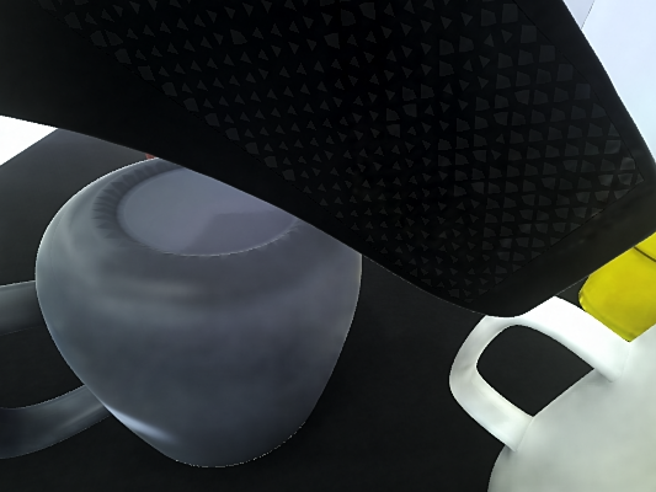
How far are the surface at <345, 411> and the blue-gray mug seen at <187, 345> from each other, in cm? A rough figure will do. Leave out the unit. Answer: 9
does the blue-gray mug seen at <187, 345> sit further than 9 cm away from the lens
Reply YES or NO. Answer: NO.
is the surface at <345, 411> closer than 7 cm to the camera
Reply YES or NO. Answer: NO.
